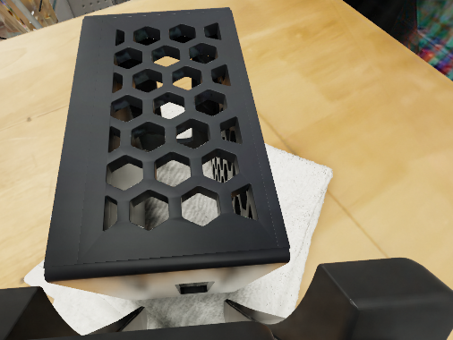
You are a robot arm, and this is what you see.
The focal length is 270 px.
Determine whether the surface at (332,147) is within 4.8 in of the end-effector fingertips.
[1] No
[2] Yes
[1]
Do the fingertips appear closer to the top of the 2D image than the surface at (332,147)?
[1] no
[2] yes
[1]
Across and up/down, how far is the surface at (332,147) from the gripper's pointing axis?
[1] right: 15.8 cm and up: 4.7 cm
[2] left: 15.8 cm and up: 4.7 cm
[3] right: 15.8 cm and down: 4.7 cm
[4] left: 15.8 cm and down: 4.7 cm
[1]
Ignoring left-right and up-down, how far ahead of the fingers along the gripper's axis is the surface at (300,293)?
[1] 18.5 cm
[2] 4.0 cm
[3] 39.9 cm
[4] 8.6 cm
[2]
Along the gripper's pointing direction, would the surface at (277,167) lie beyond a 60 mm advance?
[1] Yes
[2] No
[1]
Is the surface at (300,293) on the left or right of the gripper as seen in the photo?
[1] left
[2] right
[2]
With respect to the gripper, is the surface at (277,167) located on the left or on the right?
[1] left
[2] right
[2]
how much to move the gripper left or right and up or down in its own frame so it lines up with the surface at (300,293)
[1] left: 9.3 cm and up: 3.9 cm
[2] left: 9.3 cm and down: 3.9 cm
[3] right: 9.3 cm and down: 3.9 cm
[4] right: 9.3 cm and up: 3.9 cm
[3]
